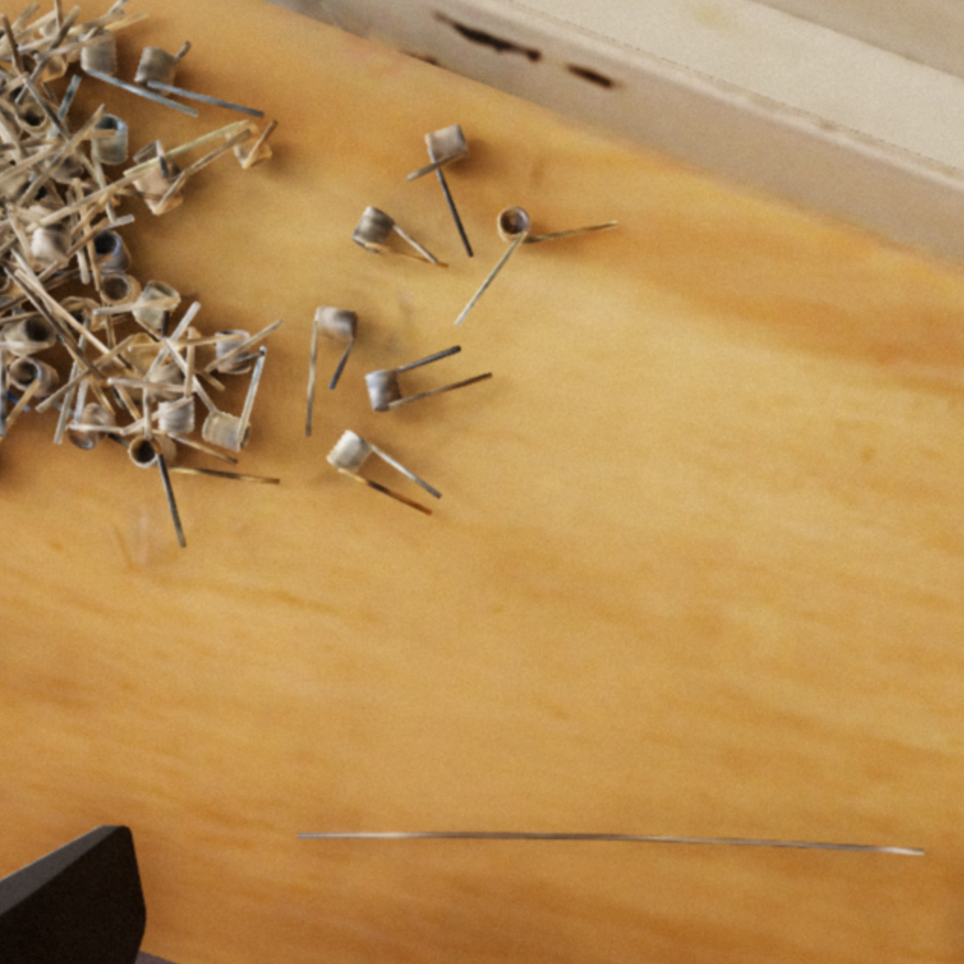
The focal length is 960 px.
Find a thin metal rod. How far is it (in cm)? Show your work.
Pixel: (707, 840)
Edges: (298, 832), (912, 847)
Size in pixels = √((912 - 298)² + (847 - 832)²) = 614 px
True size ≈ 7.9 cm
Depth = focal length × true size / size in pixels = 960 × 7.9 / 614 = 12.4 cm
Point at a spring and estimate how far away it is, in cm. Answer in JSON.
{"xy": [373, 219], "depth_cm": 12.1}
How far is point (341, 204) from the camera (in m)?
0.126
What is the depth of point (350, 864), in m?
0.125
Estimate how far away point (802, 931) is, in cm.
12.6
